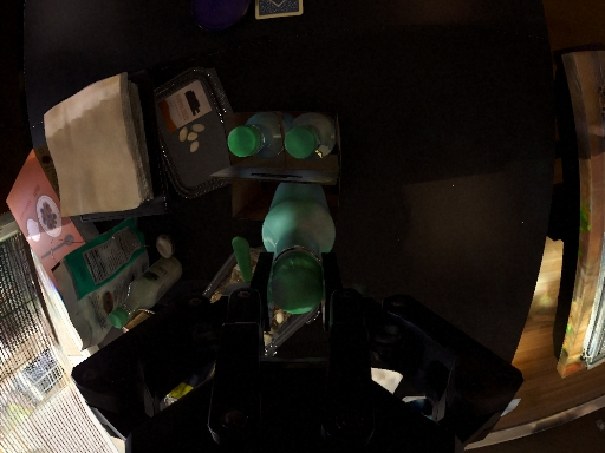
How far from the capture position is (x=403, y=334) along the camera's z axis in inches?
4.46

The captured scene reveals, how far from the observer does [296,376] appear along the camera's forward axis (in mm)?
77

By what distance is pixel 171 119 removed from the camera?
39.9cm

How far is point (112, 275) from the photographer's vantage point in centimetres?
38.7

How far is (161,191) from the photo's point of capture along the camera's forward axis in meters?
0.404

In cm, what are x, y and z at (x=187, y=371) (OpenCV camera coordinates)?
(-4.3, 5.4, 10.0)

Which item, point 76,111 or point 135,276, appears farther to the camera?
point 135,276

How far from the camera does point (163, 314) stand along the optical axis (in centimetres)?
9.7

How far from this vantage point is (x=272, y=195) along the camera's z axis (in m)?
0.402

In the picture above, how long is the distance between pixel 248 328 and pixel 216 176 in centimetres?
18.5

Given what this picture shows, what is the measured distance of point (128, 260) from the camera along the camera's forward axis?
1.401 ft

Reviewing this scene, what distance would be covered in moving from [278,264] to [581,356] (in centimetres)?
65.7

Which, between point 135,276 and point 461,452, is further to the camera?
point 135,276

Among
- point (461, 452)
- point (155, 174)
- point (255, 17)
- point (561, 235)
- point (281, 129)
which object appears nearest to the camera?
point (461, 452)

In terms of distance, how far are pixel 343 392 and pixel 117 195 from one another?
0.410 metres

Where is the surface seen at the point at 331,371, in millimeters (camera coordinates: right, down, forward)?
(7, 36, 71)

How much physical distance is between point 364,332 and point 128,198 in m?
0.389
